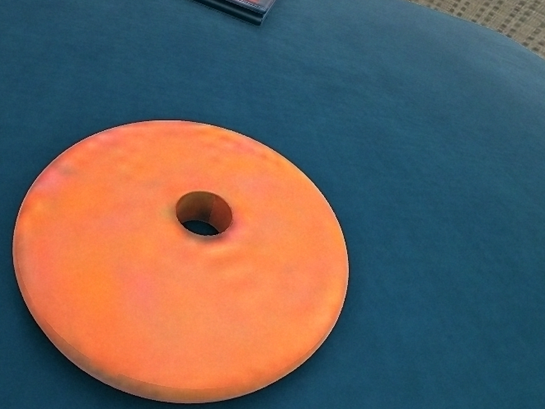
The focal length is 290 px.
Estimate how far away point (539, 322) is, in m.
0.107
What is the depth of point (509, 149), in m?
0.199
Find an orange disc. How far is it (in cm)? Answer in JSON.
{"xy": [164, 302], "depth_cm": 6.2}
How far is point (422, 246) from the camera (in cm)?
11.6
